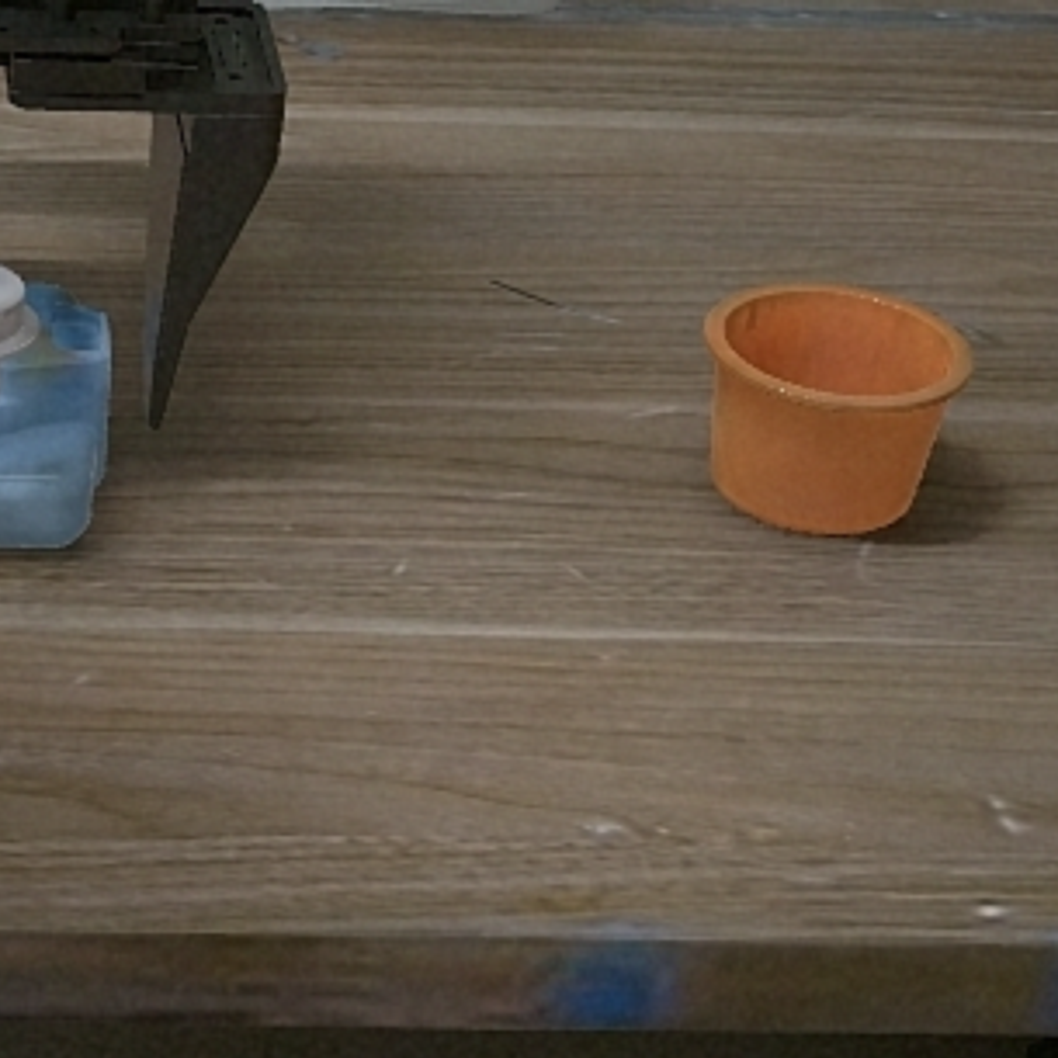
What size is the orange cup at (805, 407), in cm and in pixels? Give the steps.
True size: about 5.3 cm
Edge pixels: (711, 407), (946, 407)
Apparent size = 946 - 711 = 235 px
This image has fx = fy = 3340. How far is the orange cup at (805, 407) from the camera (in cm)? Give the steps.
Depth = focal length * true size / apparent size = 3340 * 5.3 / 235 = 75.3 cm
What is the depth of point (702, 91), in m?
0.996
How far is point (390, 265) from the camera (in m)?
0.888
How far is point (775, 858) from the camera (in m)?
0.673
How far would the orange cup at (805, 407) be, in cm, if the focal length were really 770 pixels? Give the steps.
Depth = focal length * true size / apparent size = 770 * 5.3 / 235 = 17.4 cm
